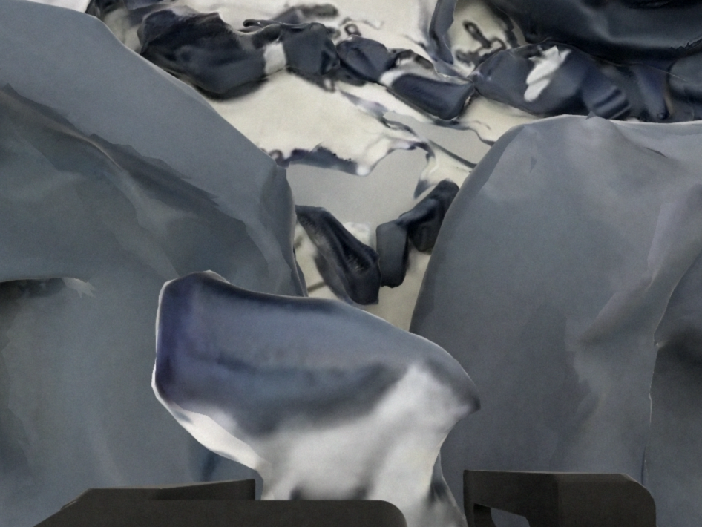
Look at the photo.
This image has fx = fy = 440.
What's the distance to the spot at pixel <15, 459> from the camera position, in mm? 297mm
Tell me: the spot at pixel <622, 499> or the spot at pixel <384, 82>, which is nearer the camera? The spot at pixel <622, 499>
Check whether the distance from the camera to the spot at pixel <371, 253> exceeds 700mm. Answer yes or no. No
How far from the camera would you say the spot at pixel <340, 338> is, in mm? 147mm
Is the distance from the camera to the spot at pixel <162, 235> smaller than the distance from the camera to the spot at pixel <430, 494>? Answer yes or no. No
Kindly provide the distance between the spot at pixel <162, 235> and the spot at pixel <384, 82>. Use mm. 440mm
